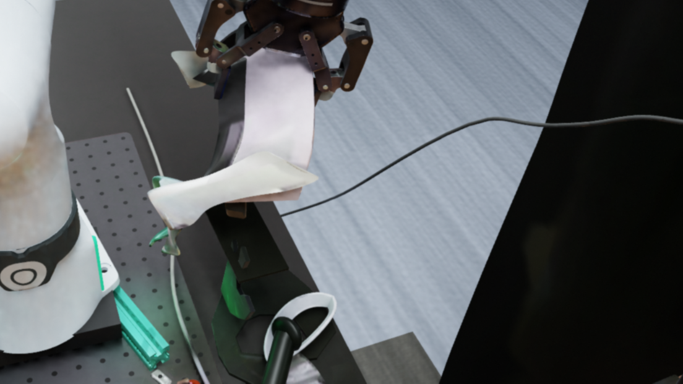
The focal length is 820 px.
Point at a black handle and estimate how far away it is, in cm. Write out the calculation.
Location: (285, 331)
Endpoints: (271, 321), (306, 346)
Apparent size = sqrt((306 - 271)^2 + (346 - 321)^2) = 43 px
Physical size: about 4.9 cm
Distance = focal length * physical size / apparent size = 820 * 4.9 / 43 = 93.4 cm
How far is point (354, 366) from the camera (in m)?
0.910
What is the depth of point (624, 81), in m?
0.956
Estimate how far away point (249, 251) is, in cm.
83.8
